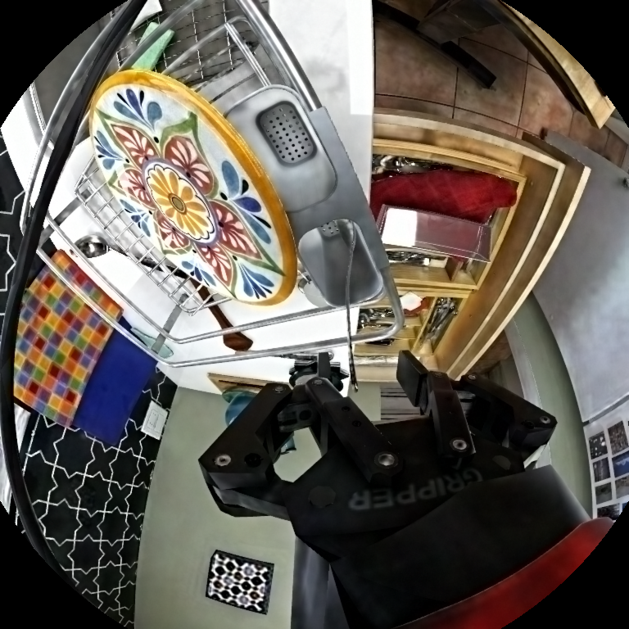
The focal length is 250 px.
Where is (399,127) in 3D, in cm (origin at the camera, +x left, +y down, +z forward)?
(-14.4, -31.9, 32.9)

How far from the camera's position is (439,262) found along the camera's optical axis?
53.3 centimetres

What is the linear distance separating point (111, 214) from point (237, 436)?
40.9 cm

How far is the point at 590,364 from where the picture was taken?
1.671 feet

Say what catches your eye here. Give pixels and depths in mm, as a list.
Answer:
- clear plastic container (392, 229): 380 mm
- silver dish rack (313, 346): 265 mm
- patterned plate (158, 169): 156 mm

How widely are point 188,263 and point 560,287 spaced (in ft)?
4.22

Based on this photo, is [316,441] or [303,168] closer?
[316,441]

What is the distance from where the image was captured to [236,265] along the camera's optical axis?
0.23 m

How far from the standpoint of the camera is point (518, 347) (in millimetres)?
904

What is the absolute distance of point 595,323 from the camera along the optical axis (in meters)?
0.50

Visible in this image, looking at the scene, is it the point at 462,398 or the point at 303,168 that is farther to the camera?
the point at 303,168

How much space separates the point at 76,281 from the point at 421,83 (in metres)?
1.33

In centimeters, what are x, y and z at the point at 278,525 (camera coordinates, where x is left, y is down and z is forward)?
(10.8, 62.6, 55.9)

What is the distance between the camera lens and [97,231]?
0.31 meters

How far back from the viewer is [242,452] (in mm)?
69

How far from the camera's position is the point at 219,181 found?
0.447 ft

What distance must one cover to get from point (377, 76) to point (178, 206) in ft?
3.46

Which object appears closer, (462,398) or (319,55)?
(462,398)
